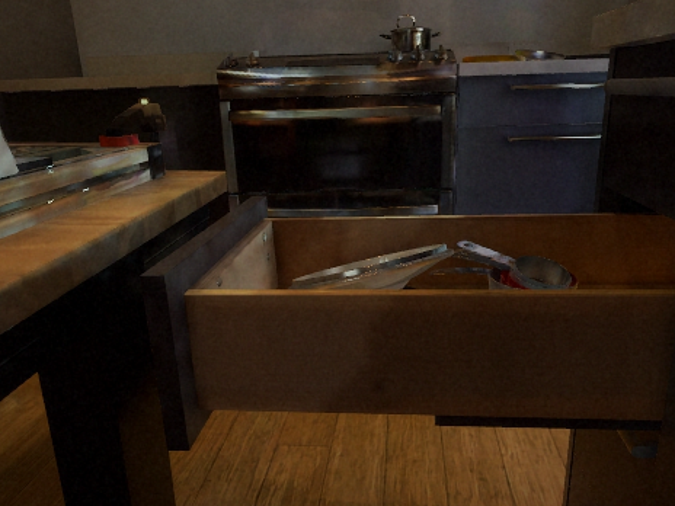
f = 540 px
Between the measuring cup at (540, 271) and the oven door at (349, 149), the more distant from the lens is the oven door.
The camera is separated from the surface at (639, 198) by 54.5 cm.
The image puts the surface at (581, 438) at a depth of 72.3 cm.
